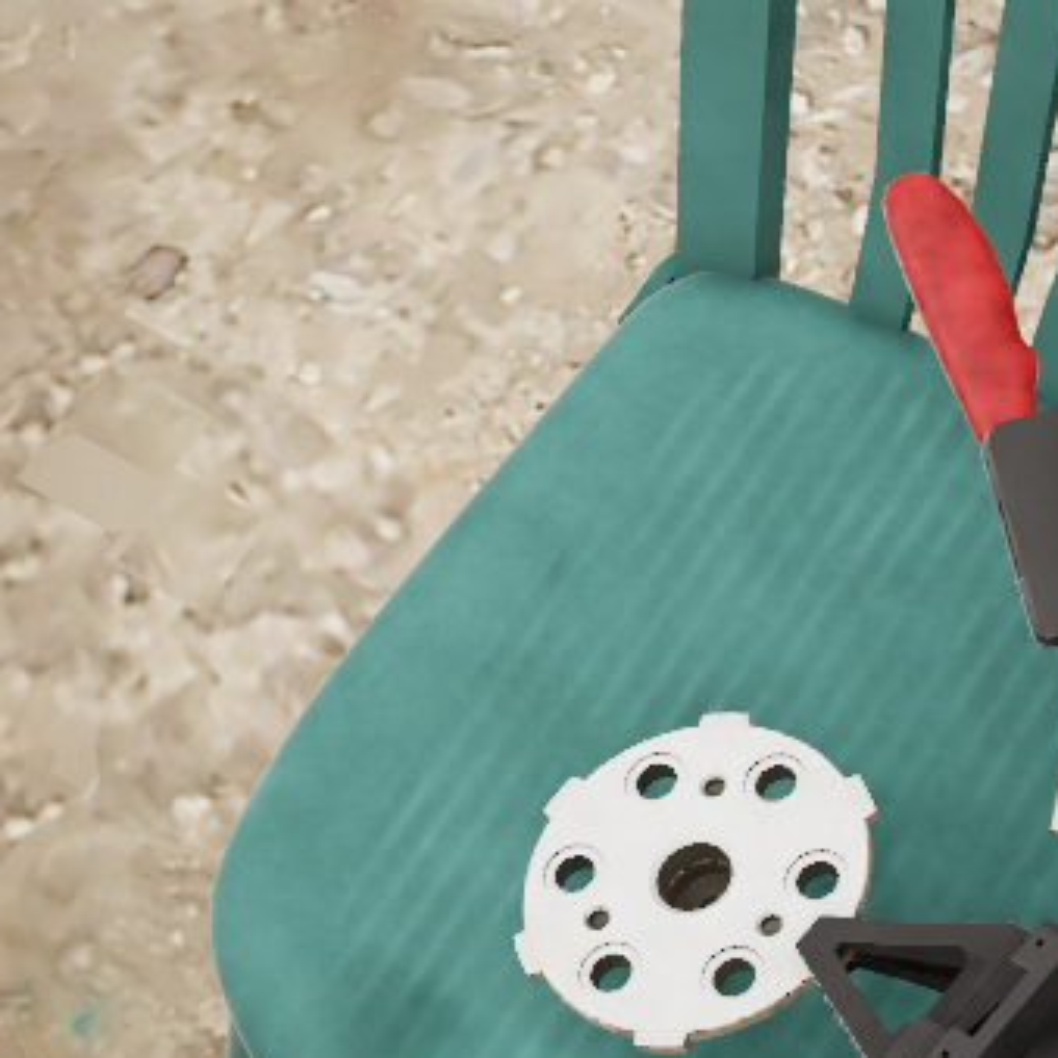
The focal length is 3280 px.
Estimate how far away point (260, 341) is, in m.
1.75
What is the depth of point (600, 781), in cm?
113.1
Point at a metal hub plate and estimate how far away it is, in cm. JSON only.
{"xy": [691, 837], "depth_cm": 110.6}
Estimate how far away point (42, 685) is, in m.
1.68
